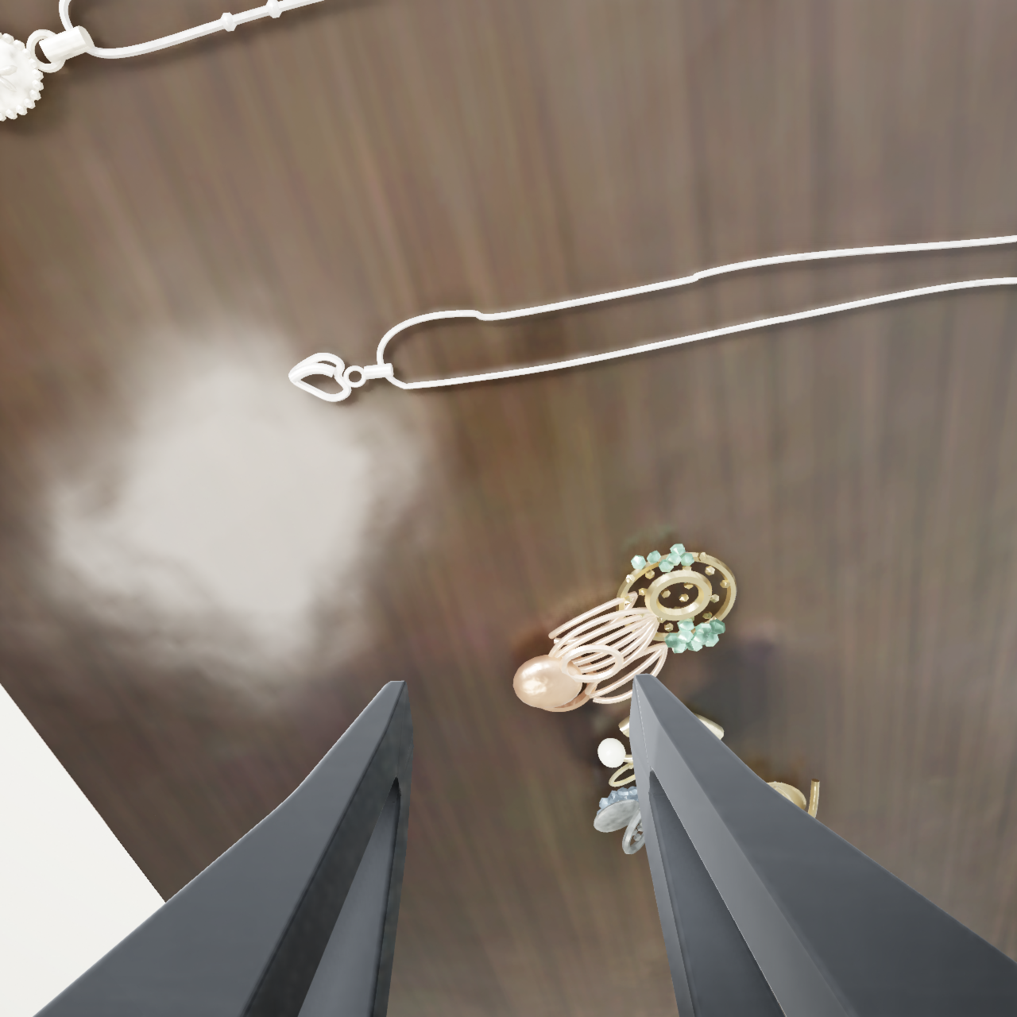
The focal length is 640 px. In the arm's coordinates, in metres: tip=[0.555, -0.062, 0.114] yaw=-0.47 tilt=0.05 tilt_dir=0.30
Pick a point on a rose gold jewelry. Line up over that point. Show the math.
Rose gold jewelry: at (554, 688)
Going straight down, the gripper lands at: (506, 553)
Gap right in the image: about 0.010 m
Gap up in the image: about -0.033 m
Image right, in the arm's axes = (cos(yaw), sin(yaw)) = (cos(-0.47), sin(-0.47)) = (0.892, -0.453)
Image up, in the arm's axes = (-sin(yaw), cos(yaw)) = (0.453, 0.892)
Move = gap right * image right + gap up * image up = 0.010 * (0.892, -0.453) + (-0.033) * (0.453, 0.892) = (-0.006, -0.034) m
Goal = tip + move = (0.555, -0.062) + (-0.006, -0.034) = (0.549, -0.096) m
Length of the move = sqrt((-0.006)^2 + (-0.034)^2) = 0.035 m
Already lined up (within 0.02 m)? 0.035 >= 0.02, so no
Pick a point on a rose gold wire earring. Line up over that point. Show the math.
Rose gold wire earring: at (568, 639)
Going straight down, the gripper lands at: (506, 553)
Gap right in the image: about 0.014 m
Gap up in the image: about -0.021 m
Image right, in the arm's axes = (cos(yaw), sin(yaw)) = (cos(-0.47), sin(-0.47)) = (0.892, -0.453)
Image up, in the arm's axes = (-sin(yaw), cos(yaw)) = (0.453, 0.892)
Move = gap right * image right + gap up * image up = 0.014 * (0.892, -0.453) + (-0.021) * (0.453, 0.892) = (0.003, -0.025) m
Goal = tip + move = (0.555, -0.062) + (0.003, -0.025) = (0.558, -0.087) m
Length of the move = sqrt(0.003^2 + (-0.025)^2) = 0.025 m
Already lined up (within 0.02 m)? 0.025 >= 0.02, so no
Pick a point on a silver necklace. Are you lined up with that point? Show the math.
Silver necklace: at (307, 364)
Going straight down, the gripper lands at: (506, 553)
Gap right in the image: about -0.039 m
Gap up in the image: about 0.048 m
Image right, in the arm's axes = (cos(yaw), sin(yaw)) = (cos(-0.47), sin(-0.47)) = (0.892, -0.453)
Image up, in the arm's axes = (-sin(yaw), cos(yaw)) = (0.453, 0.892)
Move = gap right * image right + gap up * image up = -0.039 * (0.892, -0.453) + 0.048 * (0.453, 0.892) = (-0.013, 0.060) m
Goal = tip + move = (0.555, -0.062) + (-0.013, 0.060) = (0.542, -0.002) m
Length of the move = sqrt((-0.013)^2 + 0.060^2) = 0.061 m
Lined up (within 0.02 m)? 0.061 >= 0.02, so no
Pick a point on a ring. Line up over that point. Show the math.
Ring: at (616, 809)
Going straight down, the gripper lands at: (506, 553)
Gap right in the image: about 0.028 m
Gap up in the image: about -0.080 m
Image right, in the arm's axes = (cos(yaw), sin(yaw)) = (cos(-0.47), sin(-0.47)) = (0.892, -0.453)
Image up, in the arm's axes = (-sin(yaw), cos(yaw)) = (0.453, 0.892)
Move = gap right * image right + gap up * image up = 0.028 * (0.892, -0.453) + (-0.080) * (0.453, 0.892) = (-0.011, -0.084) m
Goal = tip + move = (0.555, -0.062) + (-0.011, -0.084) = (0.544, -0.146) m
Length of the move = sqrt((-0.011)^2 + (-0.084)^2) = 0.085 m
Already lined up (within 0.02 m)? 0.085 >= 0.02, so no
